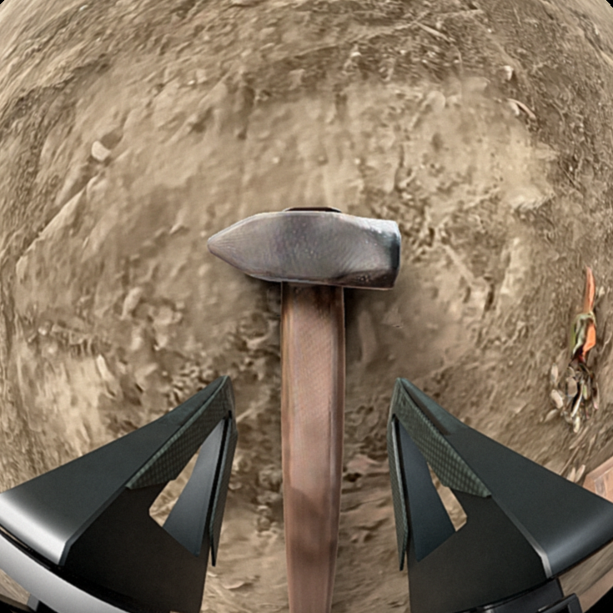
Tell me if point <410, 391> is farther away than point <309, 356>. no
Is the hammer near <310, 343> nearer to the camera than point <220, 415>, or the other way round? That would be point <220, 415>.
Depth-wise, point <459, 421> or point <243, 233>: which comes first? That would be point <459, 421>.
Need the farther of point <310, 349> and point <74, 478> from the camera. Point <310, 349> is further away.
